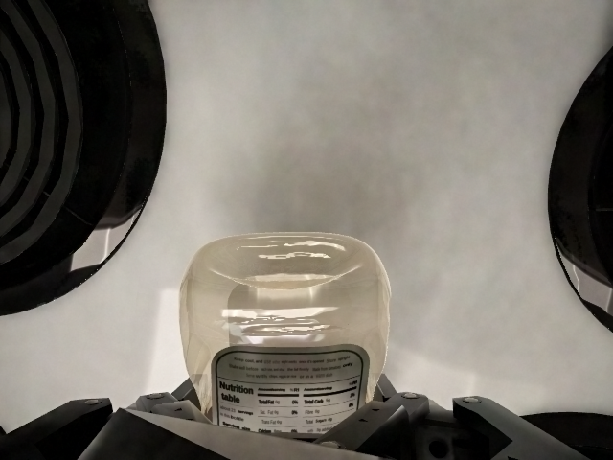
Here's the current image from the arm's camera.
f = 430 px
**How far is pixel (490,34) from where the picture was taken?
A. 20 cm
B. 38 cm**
A.

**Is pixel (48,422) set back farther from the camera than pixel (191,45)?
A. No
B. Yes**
A.

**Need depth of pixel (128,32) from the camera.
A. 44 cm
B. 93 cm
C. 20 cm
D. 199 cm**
C.

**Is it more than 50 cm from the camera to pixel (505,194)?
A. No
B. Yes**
A.

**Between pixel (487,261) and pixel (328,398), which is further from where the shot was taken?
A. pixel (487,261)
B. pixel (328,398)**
A.

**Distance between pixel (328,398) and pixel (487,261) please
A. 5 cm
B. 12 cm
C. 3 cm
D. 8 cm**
B.

